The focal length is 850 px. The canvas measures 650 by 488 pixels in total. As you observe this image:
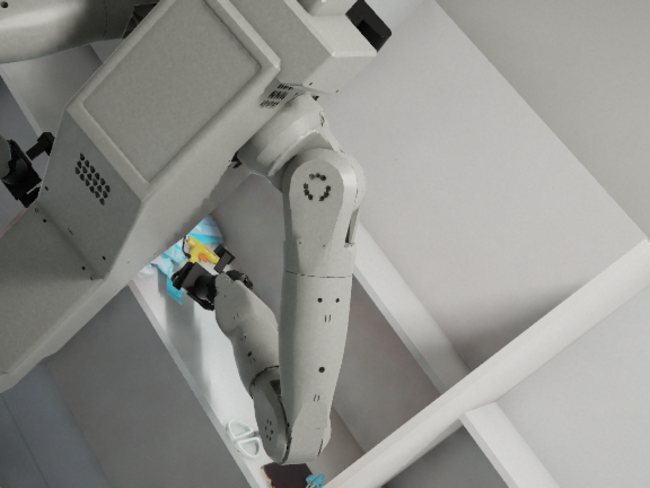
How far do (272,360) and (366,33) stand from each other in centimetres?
59.9

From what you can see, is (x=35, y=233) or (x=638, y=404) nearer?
(x=35, y=233)

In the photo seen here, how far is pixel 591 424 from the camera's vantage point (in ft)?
6.446

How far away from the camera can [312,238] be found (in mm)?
1326

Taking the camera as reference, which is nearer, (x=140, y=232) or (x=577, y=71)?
(x=140, y=232)

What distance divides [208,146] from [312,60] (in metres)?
0.190

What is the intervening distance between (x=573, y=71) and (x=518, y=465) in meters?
0.936

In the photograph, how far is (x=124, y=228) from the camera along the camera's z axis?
1.261 m

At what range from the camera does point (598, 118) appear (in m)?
2.040

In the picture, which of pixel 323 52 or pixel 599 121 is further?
pixel 599 121

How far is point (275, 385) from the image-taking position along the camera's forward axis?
59.53 inches

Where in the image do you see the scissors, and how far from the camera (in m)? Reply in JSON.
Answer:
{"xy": [252, 438], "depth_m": 1.786}

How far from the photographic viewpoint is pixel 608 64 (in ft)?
6.694

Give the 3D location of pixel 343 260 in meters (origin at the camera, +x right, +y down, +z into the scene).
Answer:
(0.029, 0.026, 1.341)

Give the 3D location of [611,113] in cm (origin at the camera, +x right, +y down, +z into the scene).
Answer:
(67.2, -30.6, 202.9)

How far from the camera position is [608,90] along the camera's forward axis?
6.679 feet

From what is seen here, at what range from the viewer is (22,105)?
2.060m

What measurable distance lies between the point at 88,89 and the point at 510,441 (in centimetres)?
124.8
